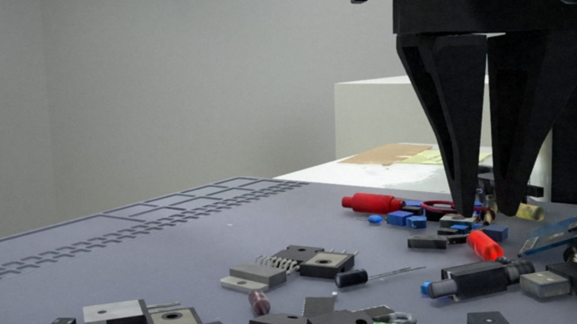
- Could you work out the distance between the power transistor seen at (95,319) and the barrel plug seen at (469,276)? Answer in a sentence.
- They're about 12.6cm apart.
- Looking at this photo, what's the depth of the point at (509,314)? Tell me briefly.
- 24.0cm, roughly.
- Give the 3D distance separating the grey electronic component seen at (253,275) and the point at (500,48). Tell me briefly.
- Best guess: 14.0cm.
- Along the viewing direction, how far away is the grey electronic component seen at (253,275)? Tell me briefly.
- Roughly 27.5cm.
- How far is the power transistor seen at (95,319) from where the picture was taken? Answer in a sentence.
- The camera is 23.3cm from the power transistor seen at (95,319).
